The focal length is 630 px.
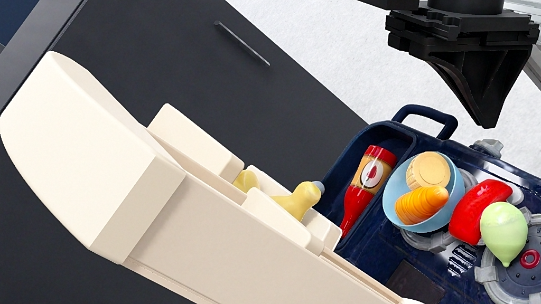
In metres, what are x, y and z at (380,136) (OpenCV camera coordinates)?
(0.120, -0.017, 0.690)

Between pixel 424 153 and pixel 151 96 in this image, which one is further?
pixel 151 96

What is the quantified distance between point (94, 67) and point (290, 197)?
33.22 inches

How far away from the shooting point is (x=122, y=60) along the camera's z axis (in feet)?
3.88

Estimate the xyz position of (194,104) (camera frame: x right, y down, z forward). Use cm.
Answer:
(-15.3, -9.6, 126.9)

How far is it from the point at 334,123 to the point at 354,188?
2.613 feet

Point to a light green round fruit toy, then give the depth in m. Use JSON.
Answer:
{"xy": [510, 230], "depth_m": 0.452}

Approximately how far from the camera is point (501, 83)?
52.5cm

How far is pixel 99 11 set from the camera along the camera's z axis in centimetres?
114.0

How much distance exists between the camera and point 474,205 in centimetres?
49.3

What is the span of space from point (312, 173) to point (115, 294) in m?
0.50

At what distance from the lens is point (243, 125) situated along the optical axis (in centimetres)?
133.1

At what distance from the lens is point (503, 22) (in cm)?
46.8

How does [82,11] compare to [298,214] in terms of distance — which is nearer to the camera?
[298,214]

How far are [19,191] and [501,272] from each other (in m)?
0.94

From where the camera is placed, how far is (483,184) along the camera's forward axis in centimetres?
50.4

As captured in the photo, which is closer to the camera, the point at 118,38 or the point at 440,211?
the point at 440,211

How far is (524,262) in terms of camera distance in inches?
18.25
